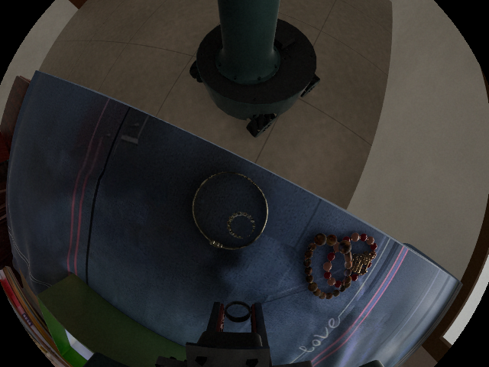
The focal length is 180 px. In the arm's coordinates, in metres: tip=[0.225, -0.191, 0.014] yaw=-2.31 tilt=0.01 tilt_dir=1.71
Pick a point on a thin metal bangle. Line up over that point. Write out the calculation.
Thin metal bangle: at (217, 245)
Spot straight below the gripper: (238, 295)
Error right in the picture ≈ -0.016 m
Error up in the picture ≈ 0.055 m
Picture right, in the arm's axes = (cos(yaw), sin(yaw)) = (cos(-2.31), sin(-2.31)) = (-0.674, -0.739)
Picture up, in the arm's axes = (-sin(yaw), cos(yaw)) = (0.739, -0.674)
Move = error right × picture right + error up × picture up = -0.016 × (-0.674, -0.739) + 0.055 × (0.739, -0.674) = (0.051, -0.025) m
Target = tip + move = (0.225, -0.191) + (0.051, -0.025) = (0.276, -0.216) m
Length of the move = √(0.051² + (-0.025)²) = 0.057 m
Lined up before moving (within 0.02 m)? 0.057 ≥ 0.02, so no
